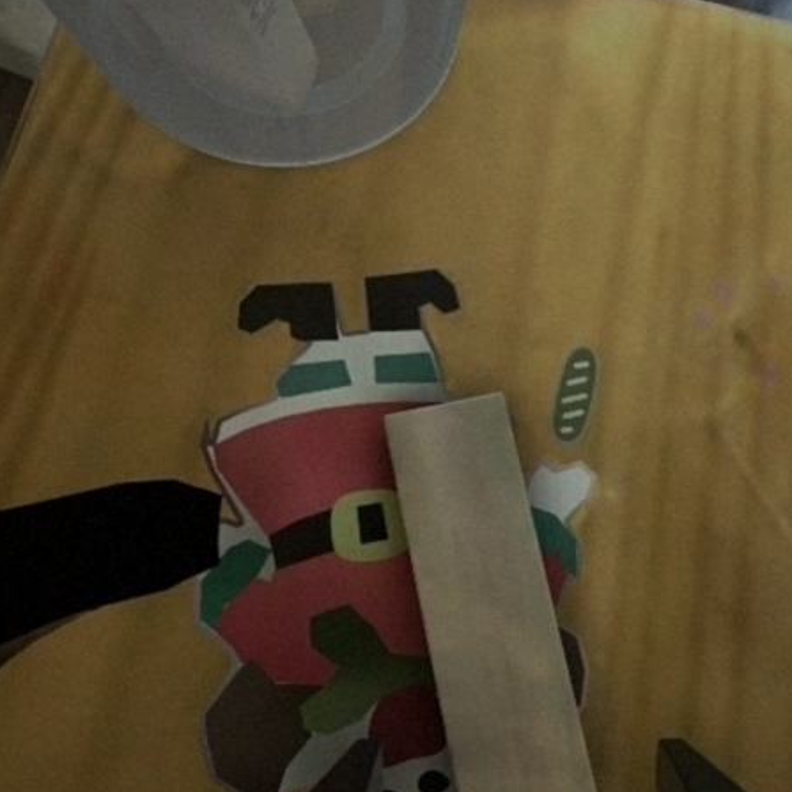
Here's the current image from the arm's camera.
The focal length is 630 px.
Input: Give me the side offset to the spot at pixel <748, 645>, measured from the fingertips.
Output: right: 2 in
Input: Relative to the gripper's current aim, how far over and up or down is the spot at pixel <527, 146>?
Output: right: 0 in, up: 5 in
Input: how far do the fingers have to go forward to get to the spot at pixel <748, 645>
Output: 1 in
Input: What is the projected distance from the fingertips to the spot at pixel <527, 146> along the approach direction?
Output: 2 in
